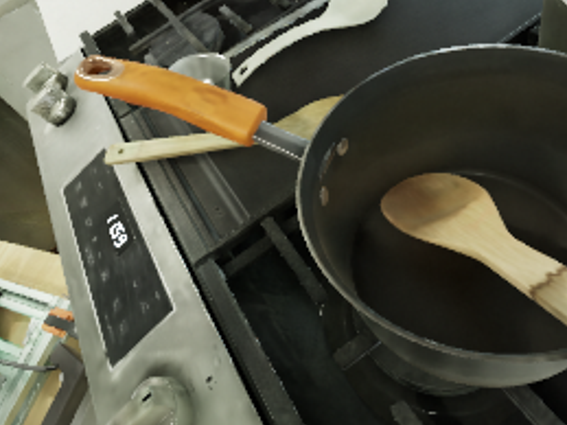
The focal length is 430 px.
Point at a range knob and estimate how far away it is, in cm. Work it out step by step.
Location: (147, 408)
Edge pixels: (114, 416), (192, 416)
Size in the image = 192 − 114 = 78 px
Real size ≈ 5.4 cm
Depth = focal length × real size ÷ size in the image = 430 × 5.4 ÷ 78 = 29.8 cm
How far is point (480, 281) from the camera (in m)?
0.270
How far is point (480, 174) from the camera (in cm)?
31.0
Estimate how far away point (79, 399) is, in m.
0.530
